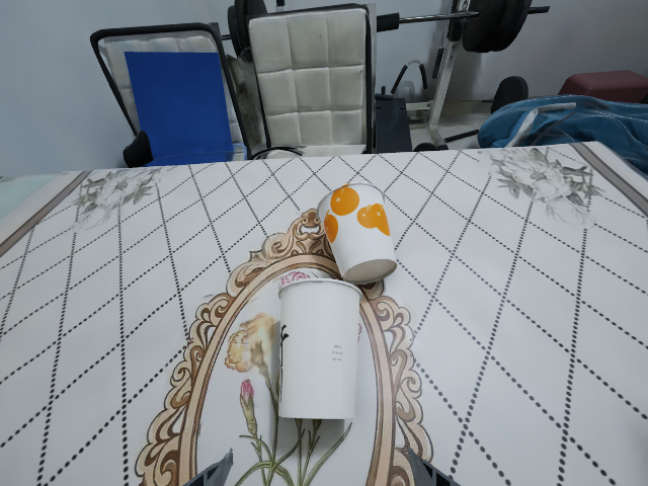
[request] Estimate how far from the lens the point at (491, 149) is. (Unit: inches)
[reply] Approximately 16 in.
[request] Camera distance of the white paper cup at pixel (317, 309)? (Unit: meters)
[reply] Somewhere near 0.18 m.
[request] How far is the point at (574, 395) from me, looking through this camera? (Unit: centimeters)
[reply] 19 cm or so.
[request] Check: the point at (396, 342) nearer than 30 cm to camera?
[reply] Yes.
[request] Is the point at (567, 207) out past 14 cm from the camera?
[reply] Yes.
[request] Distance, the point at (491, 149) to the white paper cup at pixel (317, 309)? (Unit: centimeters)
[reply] Approximately 42 cm.
